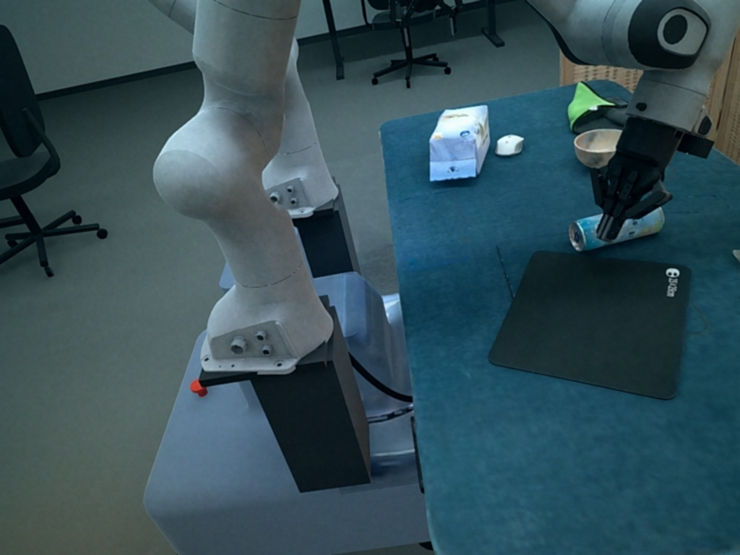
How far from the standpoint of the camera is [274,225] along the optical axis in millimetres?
759

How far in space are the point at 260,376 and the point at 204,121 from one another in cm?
39.6

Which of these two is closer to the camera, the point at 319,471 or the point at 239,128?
the point at 239,128

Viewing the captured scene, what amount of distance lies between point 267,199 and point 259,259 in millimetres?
92

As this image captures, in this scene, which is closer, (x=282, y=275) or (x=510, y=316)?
(x=282, y=275)

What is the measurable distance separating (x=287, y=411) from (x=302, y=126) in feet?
2.000

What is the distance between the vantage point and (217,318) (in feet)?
2.837

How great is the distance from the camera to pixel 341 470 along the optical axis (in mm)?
1030

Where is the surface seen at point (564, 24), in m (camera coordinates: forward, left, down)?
(0.744, -0.262, -0.341)

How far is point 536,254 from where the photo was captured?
98.5 cm

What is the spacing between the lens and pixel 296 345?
33.44 inches

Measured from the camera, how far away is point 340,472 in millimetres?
1032

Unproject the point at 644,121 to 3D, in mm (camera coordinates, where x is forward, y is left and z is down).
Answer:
(736, -367, -209)

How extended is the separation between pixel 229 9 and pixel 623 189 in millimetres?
566

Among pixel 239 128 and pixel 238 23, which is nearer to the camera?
pixel 238 23

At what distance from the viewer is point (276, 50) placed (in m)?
0.616

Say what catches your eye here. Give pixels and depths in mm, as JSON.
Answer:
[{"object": "white computer mouse", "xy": [511, 147], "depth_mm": 1320}]

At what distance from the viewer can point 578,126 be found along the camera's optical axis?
1386 mm
